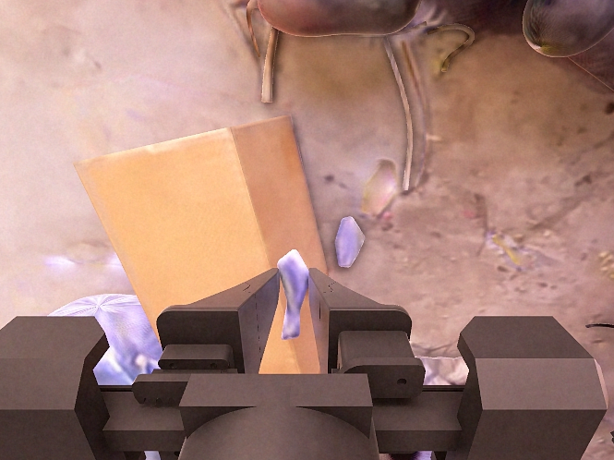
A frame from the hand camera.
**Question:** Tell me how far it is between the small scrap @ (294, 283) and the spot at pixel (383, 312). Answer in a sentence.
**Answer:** The spot at pixel (383, 312) lies at a distance from the small scrap @ (294, 283) of about 3.0 in.

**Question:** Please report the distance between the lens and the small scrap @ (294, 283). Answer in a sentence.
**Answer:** Along the camera's viewing axis, the small scrap @ (294, 283) is 7.3 in out.

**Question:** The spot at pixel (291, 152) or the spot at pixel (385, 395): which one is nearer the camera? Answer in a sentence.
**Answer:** The spot at pixel (291, 152) and the spot at pixel (385, 395) differ in depth, and the closer of them is the spot at pixel (385, 395).

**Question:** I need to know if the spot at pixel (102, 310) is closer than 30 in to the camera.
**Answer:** Yes.

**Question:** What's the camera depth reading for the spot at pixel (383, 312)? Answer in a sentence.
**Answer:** The estimated depth of the spot at pixel (383, 312) from the camera is 4.6 in.

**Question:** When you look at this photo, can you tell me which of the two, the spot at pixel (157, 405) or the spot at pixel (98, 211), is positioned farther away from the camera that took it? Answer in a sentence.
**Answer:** Of the spot at pixel (157, 405) and the spot at pixel (98, 211), the one sitting further away is the spot at pixel (98, 211).

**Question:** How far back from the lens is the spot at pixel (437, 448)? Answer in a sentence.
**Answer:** The spot at pixel (437, 448) lies at roughly 4.2 in from the camera.

